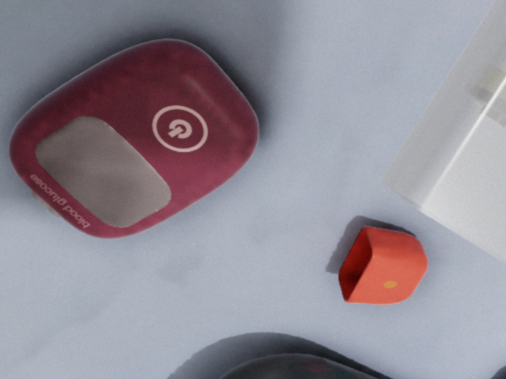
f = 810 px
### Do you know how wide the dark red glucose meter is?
~0.054 metres

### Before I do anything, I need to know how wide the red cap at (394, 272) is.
~0.030 metres

